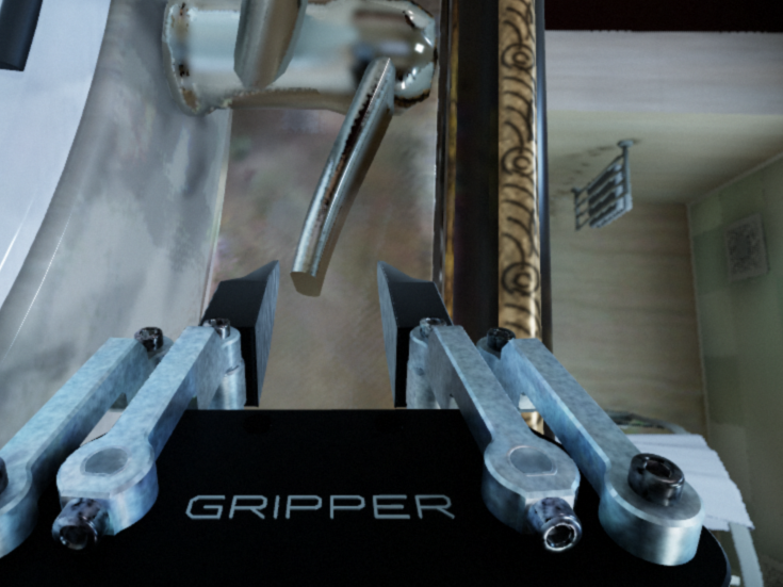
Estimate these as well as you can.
how should the end effector move to reach the spot at pixel <777, 62>, relative to itself -> Right: 0.252 m / up: 0.064 m / forward: 0.152 m
How far to the side of the end effector does the spot at pixel <764, 207> lie? -> Right: 0.229 m
How far ahead, along the approach direction, is the spot at pixel <764, 207> from the gripper fingers? -> 0.110 m
